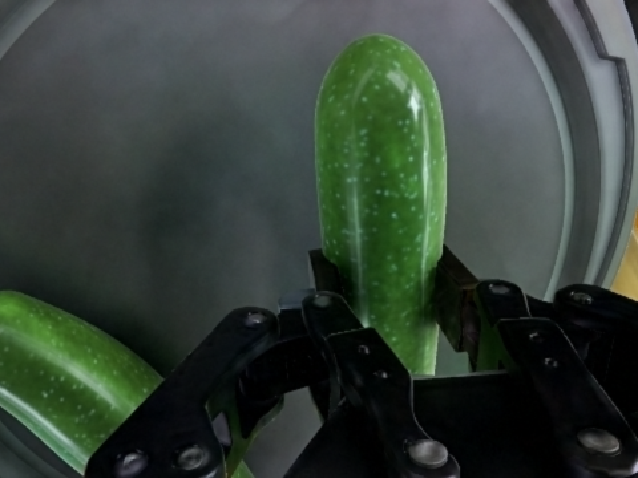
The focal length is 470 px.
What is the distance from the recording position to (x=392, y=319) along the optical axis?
149 millimetres

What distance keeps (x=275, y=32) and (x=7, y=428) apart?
0.202 metres

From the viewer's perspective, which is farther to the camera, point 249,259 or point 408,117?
point 249,259

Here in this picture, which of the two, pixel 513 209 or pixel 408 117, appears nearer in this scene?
pixel 408 117

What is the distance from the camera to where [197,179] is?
183mm

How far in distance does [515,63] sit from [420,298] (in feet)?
0.404

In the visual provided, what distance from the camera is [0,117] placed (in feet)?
0.508

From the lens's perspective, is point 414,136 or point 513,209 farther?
point 513,209

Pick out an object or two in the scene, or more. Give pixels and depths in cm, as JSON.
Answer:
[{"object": "zucchini", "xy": [368, 122], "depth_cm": 13.1}]

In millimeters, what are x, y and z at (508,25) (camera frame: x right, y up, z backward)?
(79, 89, -202)

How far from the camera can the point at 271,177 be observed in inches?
7.58

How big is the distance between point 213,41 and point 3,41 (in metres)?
0.070

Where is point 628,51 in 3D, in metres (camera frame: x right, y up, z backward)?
(0.132, 0.081, -0.212)

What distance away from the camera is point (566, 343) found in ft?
0.318

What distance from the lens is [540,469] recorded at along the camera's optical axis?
7.7 centimetres

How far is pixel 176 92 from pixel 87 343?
99 mm

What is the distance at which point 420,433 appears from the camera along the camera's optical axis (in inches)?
3.05

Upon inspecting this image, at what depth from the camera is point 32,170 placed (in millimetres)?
164
